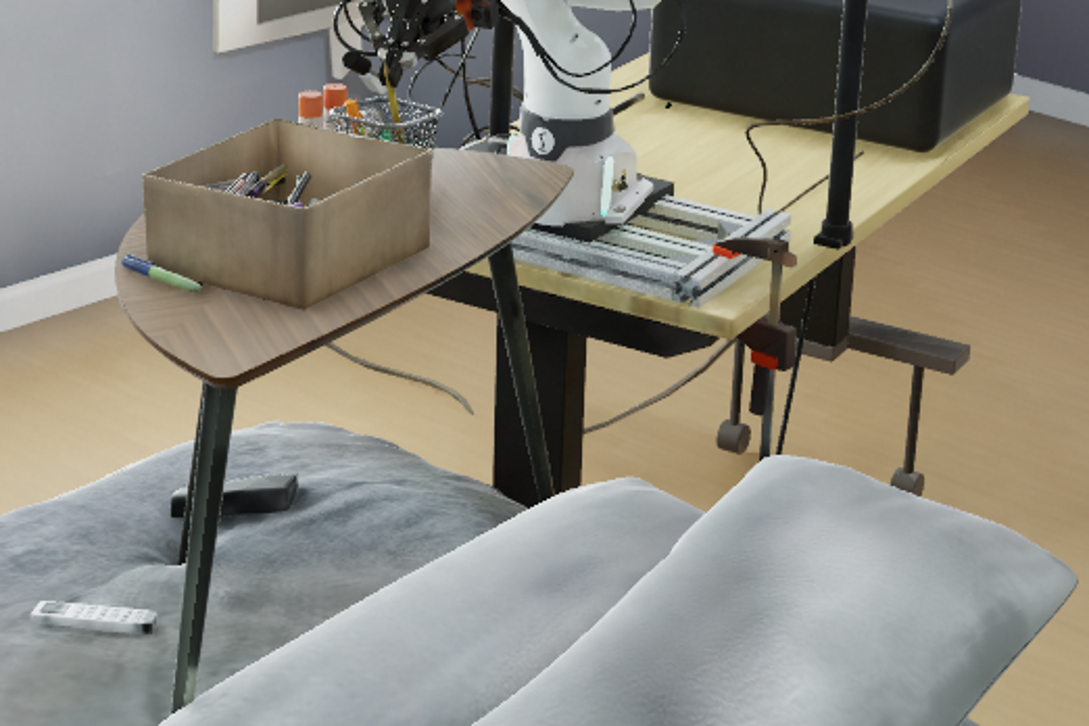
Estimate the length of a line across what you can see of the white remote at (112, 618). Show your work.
Actual size ≈ 14.7 cm
Opposite edges: (31, 611), (158, 623)
Size in pixels = √((158 − 31)² + (623 − 611)²) = 128 px
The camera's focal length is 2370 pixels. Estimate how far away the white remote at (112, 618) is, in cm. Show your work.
Distance from the camera = focal length × actual size ÷ size in pixels = 2370 × 14.7 ÷ 128 = 272.2 cm
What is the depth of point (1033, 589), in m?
2.382
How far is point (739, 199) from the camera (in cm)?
332.2
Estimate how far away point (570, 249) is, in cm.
304.2
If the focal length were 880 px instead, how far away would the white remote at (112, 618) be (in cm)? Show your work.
Distance from the camera = focal length × actual size ÷ size in pixels = 880 × 14.7 ÷ 128 = 101.1 cm
